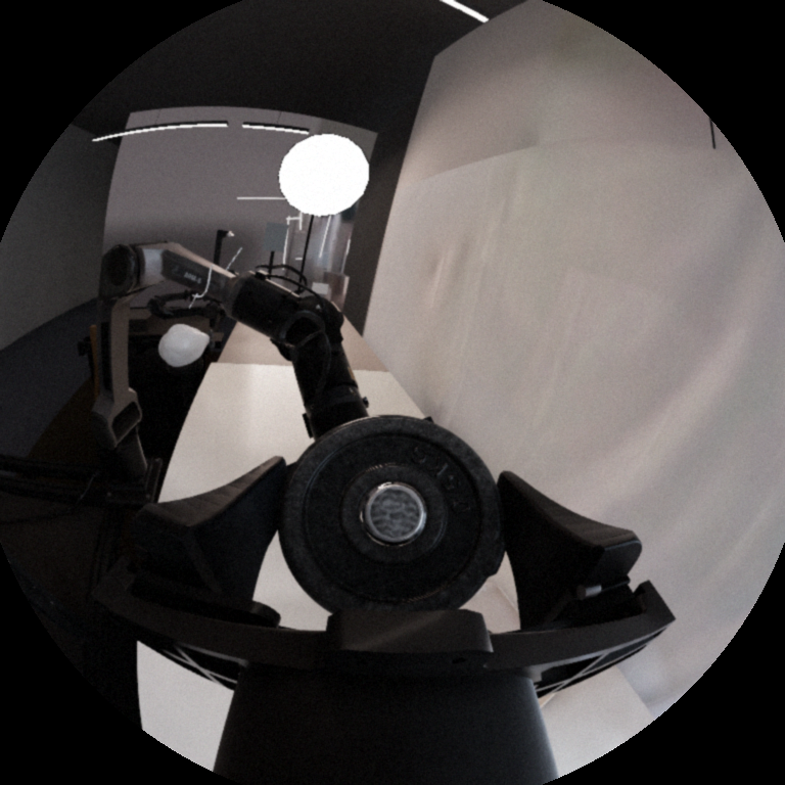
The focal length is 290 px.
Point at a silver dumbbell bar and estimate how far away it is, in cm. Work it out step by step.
Position in the image: (385, 515)
Edges: (361, 514), (426, 514)
Span in the image = 426 - 361 = 65 px
Physical span ≈ 2.4 cm
Depth = focal length · physical span / span in the image = 290 · 2.4 / 65 = 10.7 cm
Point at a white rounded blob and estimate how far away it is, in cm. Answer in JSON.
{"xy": [174, 341], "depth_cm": 83.5}
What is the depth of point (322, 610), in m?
0.343
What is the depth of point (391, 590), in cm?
8.7
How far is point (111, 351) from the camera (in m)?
0.270
